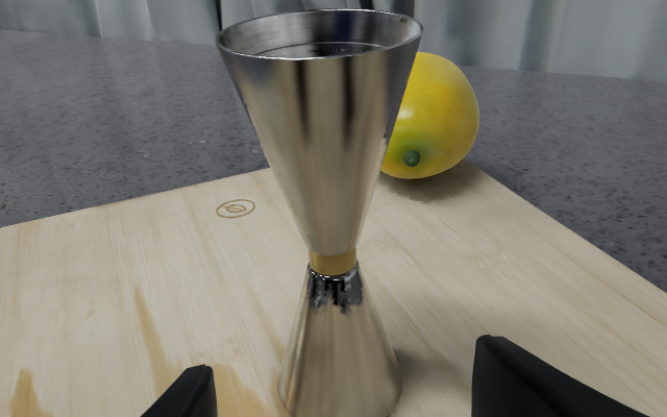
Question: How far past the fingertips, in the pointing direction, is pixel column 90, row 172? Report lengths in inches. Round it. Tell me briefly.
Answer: 10 in.

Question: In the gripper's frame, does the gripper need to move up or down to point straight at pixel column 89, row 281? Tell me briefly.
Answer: The gripper should go down.

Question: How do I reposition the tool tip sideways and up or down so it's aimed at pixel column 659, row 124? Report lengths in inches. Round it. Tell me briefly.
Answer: Shift 10 in right and 1 in up.

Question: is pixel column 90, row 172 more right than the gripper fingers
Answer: No.

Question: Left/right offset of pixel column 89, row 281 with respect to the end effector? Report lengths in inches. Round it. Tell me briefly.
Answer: Something like 4 in left.

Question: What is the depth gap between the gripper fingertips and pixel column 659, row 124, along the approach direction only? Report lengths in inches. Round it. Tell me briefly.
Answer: Close to 11 in.

